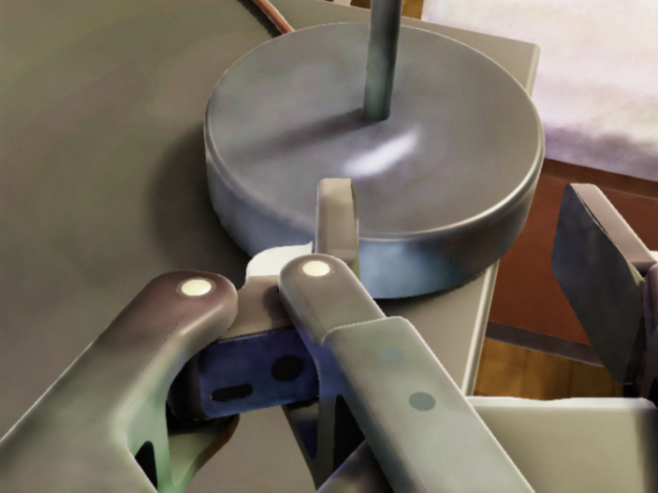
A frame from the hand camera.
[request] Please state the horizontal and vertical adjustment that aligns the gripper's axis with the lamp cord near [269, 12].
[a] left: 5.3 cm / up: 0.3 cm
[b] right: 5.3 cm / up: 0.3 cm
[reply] a
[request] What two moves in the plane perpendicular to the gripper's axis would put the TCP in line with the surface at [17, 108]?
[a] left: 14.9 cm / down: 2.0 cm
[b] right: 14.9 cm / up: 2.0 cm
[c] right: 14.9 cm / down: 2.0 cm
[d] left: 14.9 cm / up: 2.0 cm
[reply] a
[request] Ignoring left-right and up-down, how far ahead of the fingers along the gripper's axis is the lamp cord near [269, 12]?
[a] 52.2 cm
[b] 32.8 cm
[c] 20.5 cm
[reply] c
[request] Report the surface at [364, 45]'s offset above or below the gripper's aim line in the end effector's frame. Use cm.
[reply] up: 0.4 cm
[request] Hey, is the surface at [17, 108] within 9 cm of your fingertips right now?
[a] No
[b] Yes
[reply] a
